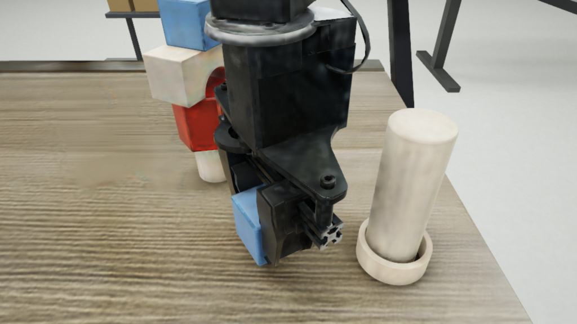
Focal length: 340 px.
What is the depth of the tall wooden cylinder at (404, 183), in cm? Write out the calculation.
Physical size: about 2.8 cm
Edges: (377, 174), (437, 194)
Size in pixels = sqrt((437 - 377)^2 + (194 - 174)^2) = 63 px
Depth = focal length * physical size / size in pixels = 340 * 2.8 / 63 = 15.1 cm
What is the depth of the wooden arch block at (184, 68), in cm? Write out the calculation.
Physical size: about 3.4 cm
Edges: (184, 48), (184, 106)
Size in pixels = 106 - 48 = 58 px
Depth = focal length * physical size / size in pixels = 340 * 3.4 / 58 = 19.9 cm
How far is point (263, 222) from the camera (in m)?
0.15
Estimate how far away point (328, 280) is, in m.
0.19
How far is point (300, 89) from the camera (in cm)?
12.9
